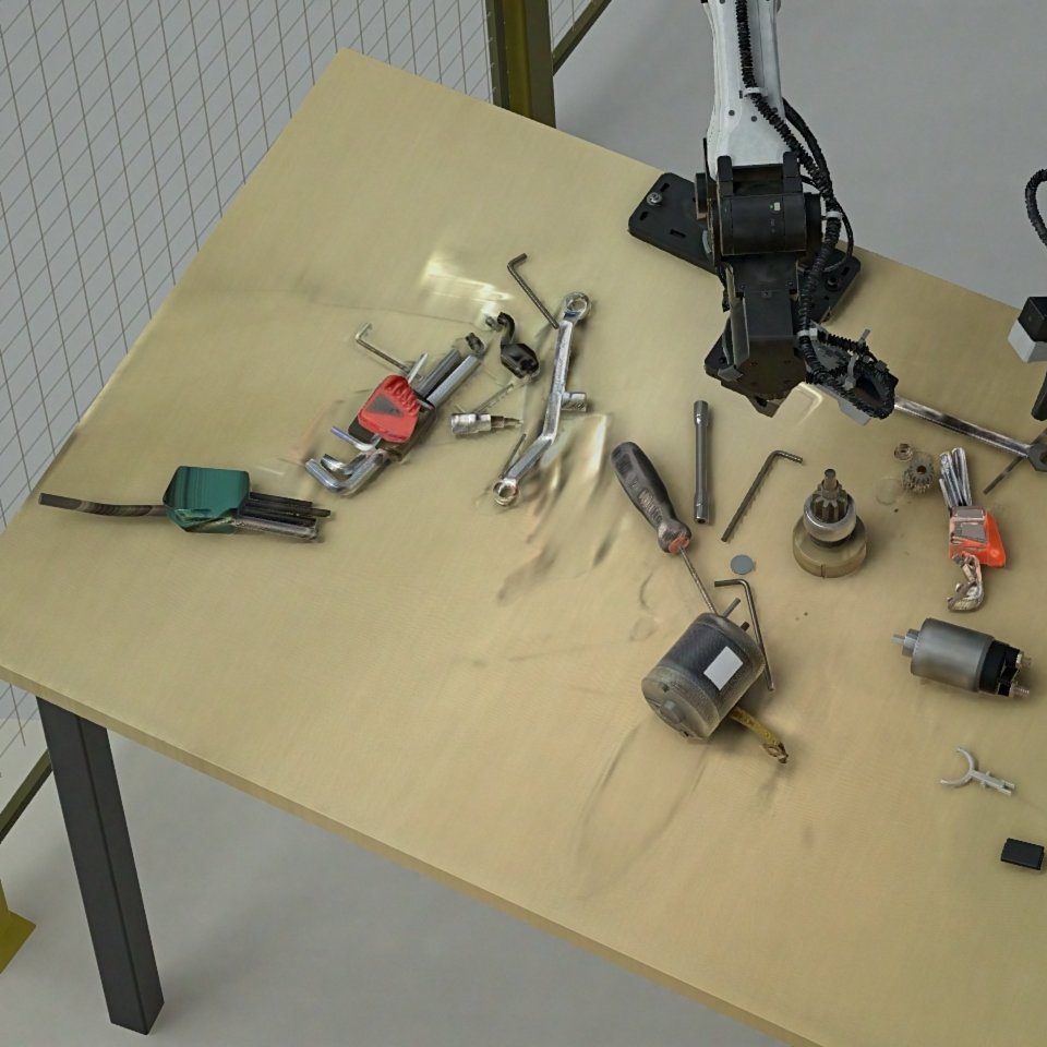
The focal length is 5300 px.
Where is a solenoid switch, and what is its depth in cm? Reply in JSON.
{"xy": [991, 670], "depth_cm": 429.2}
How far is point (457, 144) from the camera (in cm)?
464.4
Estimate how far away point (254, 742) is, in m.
4.314
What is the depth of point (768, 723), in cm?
431.6
